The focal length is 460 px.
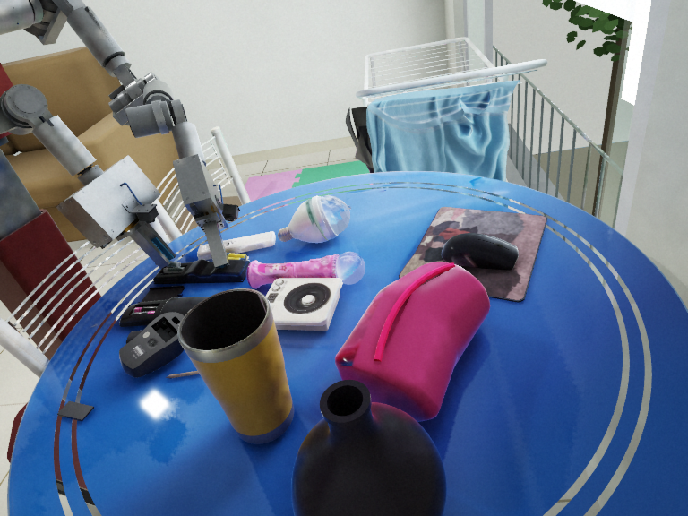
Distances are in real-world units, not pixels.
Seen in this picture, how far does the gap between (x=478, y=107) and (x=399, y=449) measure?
1.11m

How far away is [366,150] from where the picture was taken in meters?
1.60

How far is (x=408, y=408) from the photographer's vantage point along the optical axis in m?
0.46

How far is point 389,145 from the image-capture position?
1366 millimetres

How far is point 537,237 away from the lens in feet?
2.39

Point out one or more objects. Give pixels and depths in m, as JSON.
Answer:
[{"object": "pink toy microphone", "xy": [345, 264], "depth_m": 0.694}, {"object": "clothes drying rack", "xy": [509, 70], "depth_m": 1.061}, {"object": "black computer mouse", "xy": [158, 342], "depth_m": 0.642}, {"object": "pink bag", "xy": [415, 322], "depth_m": 0.497}, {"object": "yellow tumbler", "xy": [244, 378], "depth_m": 0.444}, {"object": "disco light bulb", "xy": [320, 224], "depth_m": 0.788}]

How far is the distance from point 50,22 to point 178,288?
0.73m

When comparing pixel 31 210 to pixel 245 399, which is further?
pixel 31 210

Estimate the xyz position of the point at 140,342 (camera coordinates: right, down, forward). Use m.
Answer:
(-0.286, 0.119, 0.649)

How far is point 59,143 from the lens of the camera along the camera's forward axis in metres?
0.69

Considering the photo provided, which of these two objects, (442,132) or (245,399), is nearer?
(245,399)

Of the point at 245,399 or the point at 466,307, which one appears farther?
the point at 466,307

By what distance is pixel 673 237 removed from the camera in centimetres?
65.9

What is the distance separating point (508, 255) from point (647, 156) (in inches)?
10.39

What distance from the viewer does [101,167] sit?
2.38m

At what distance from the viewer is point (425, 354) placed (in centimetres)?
47.7

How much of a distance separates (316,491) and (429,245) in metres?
0.49

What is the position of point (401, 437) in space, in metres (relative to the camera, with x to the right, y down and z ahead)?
(0.045, 0.139, 0.357)
